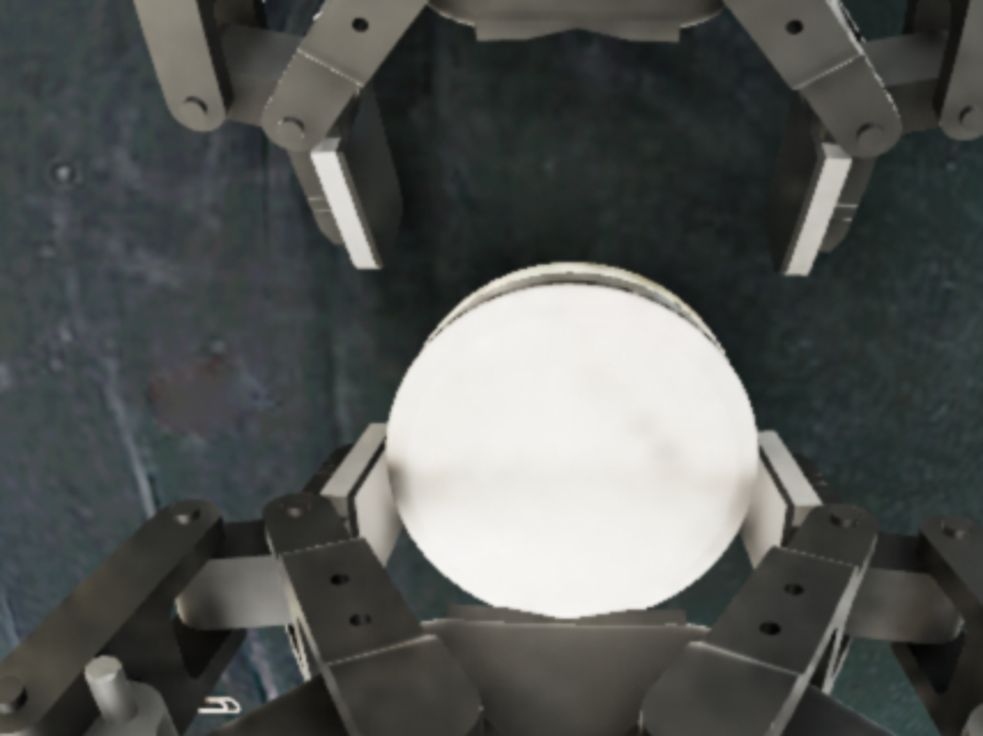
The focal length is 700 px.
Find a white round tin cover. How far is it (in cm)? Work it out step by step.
Position in the image: (625, 447)
Opposite edges: (387, 451), (756, 451)
Size in the image = 756 − 387 = 369 px
Actual size ≈ 7.1 cm
Distance from the camera = focal length × actual size ÷ size in the image = 700 × 7.1 ÷ 369 = 13.5 cm
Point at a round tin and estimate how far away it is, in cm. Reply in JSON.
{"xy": [588, 272], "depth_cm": 13.5}
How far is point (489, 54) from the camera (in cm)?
16.1
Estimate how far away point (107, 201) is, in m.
0.169
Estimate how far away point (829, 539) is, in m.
0.100
